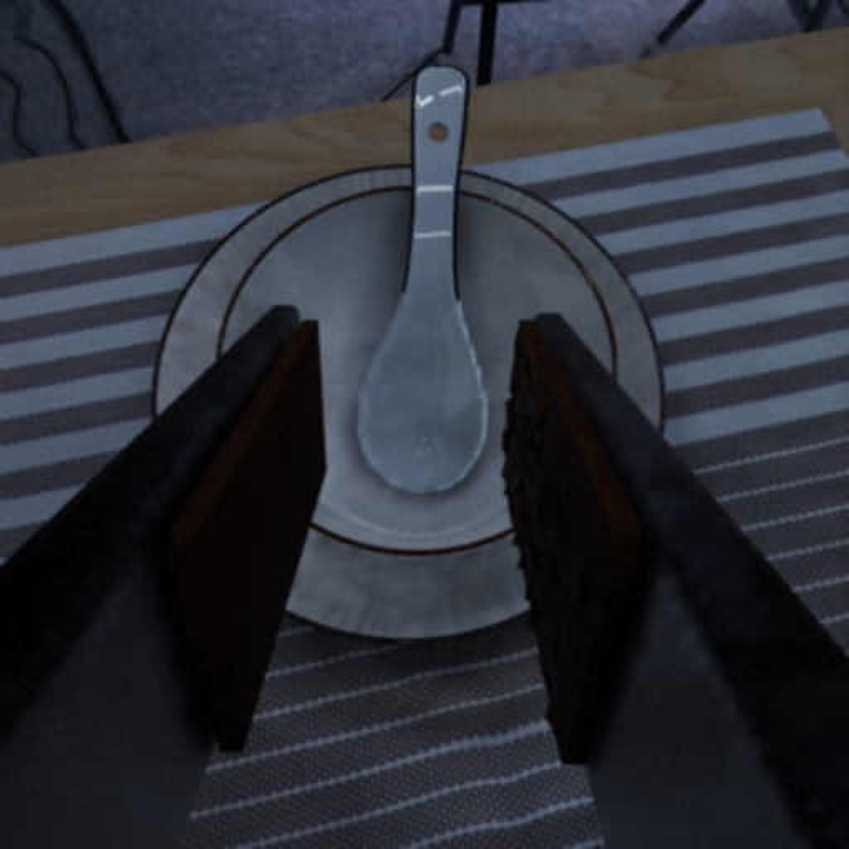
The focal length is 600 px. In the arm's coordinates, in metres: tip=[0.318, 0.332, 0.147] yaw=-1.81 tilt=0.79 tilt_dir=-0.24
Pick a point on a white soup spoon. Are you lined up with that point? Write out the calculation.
White soup spoon: at (438, 388)
Where the gripper would land if lowered straight down: (416, 518)
Gap right in the image ≈ 0.006 m
Gap up in the image ≈ 0.047 m
Image right, in the arm's axes = (cos(yaw), sin(yaw)) = (cos(-1.81), sin(-1.81)) = (-0.237, -0.972)
Image up, in the arm's axes = (-sin(yaw), cos(yaw)) = (0.972, -0.237)
Move = gap right × image right + gap up × image up = 0.006 × (-0.237, -0.972) + 0.047 × (0.972, -0.237) = (0.044, -0.017) m
Target = tip + move = (0.318, 0.332) + (0.044, -0.017) = (0.362, 0.315) m
Length of the move = √(0.044² + (-0.017)²) = 0.047 m
Lined up (within 0.02 m)? 0.047 ≥ 0.02, so no
